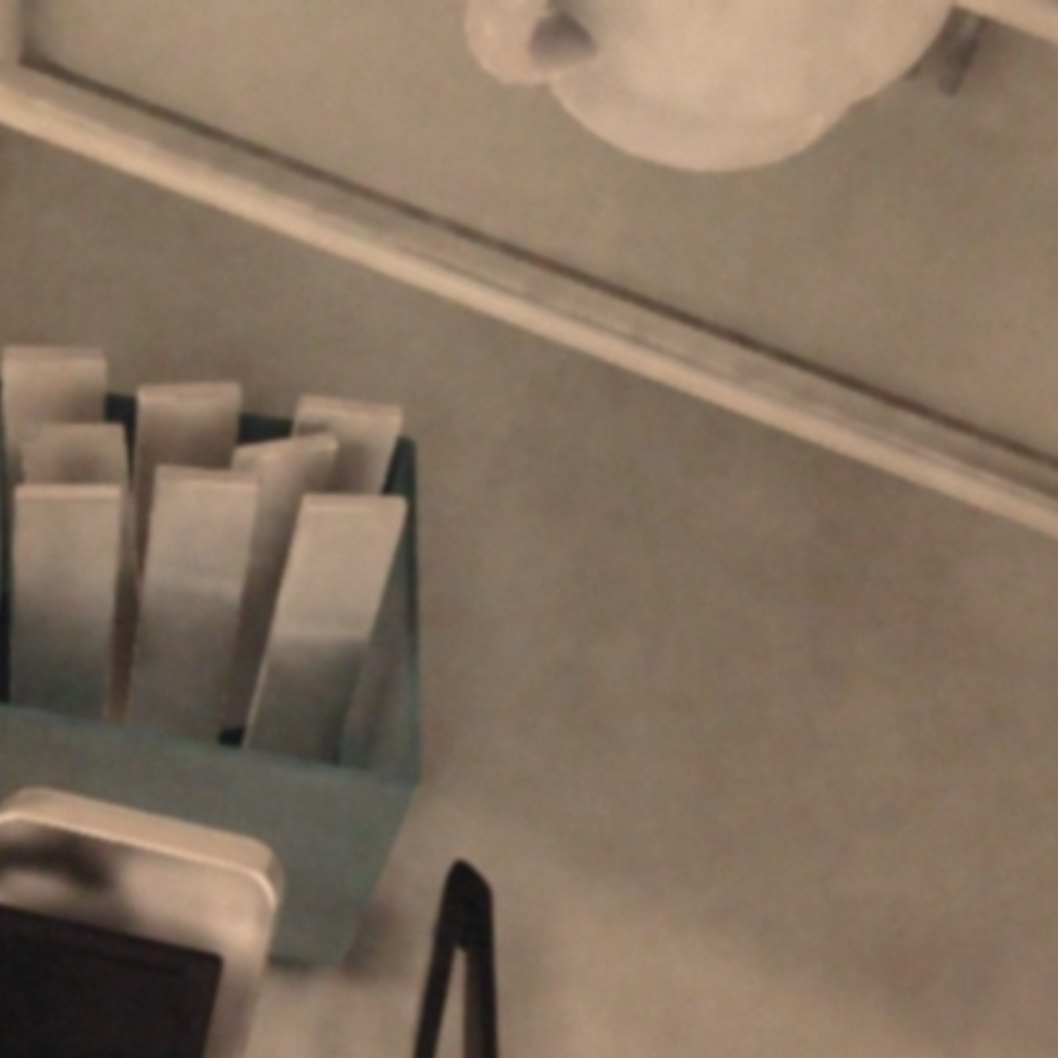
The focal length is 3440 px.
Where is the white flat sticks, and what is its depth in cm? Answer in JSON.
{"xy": [257, 619], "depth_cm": 61.2}
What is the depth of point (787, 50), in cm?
49.4
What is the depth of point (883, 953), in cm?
64.7
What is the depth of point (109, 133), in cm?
52.7
